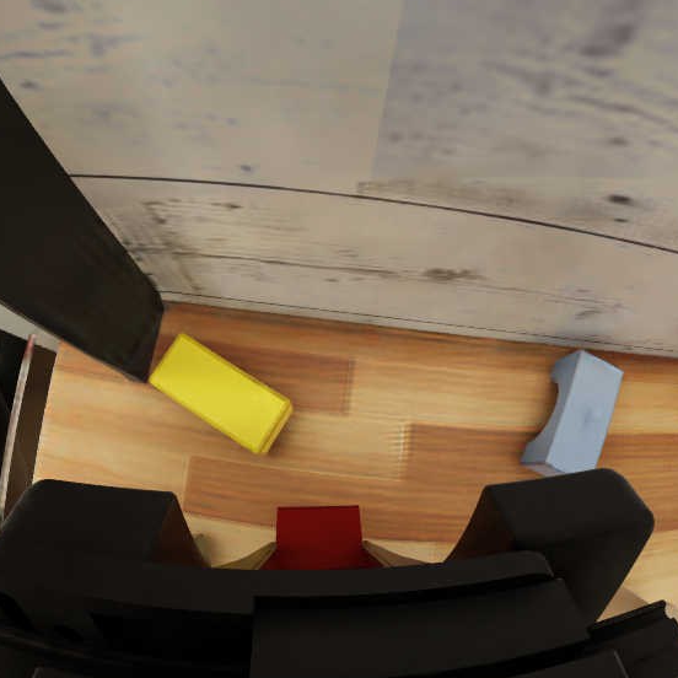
The camera is separated from the bridge block at pixel <592, 389> by 8.4 inches.
The yellow block at pixel <242, 420> and the bridge block at pixel <592, 389> are 6.6 inches apart.
Measured from the camera, the yellow block at pixel <242, 420> is 7.9 inches away.
Between the spot at pixel <392, 651> and the spot at pixel <582, 401>, the distance is 8.3 inches.
